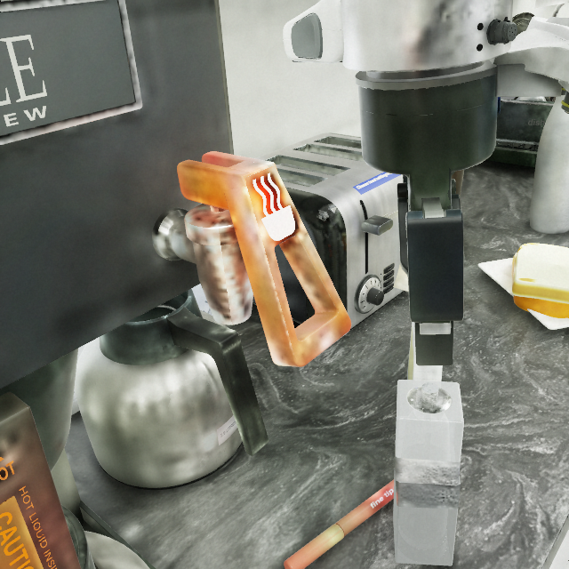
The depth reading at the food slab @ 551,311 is 76.6 cm.
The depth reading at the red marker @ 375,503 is 53.0 cm.
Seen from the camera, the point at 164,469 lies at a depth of 56.1 cm.
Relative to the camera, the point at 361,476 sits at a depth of 57.4 cm.
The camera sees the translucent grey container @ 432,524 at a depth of 46.5 cm.
